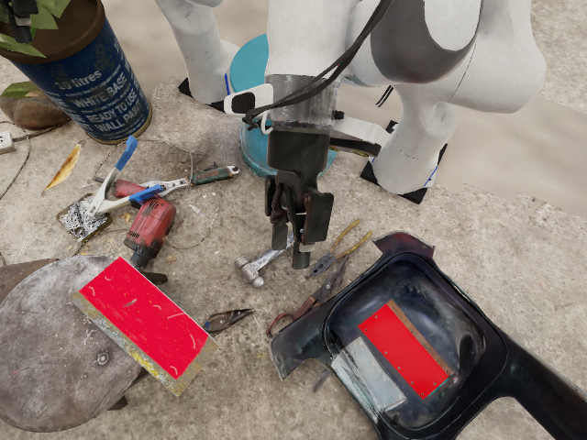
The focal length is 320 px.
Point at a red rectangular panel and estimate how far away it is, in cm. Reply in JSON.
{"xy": [171, 345], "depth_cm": 45.7}
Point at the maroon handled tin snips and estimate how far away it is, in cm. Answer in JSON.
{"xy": [335, 280], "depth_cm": 74.5}
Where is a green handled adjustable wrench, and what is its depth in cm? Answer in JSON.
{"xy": [210, 177], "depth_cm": 83.5}
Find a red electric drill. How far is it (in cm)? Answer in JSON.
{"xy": [155, 219], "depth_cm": 74.2}
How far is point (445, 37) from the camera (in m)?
0.271
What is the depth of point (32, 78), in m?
0.667
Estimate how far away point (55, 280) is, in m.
0.481
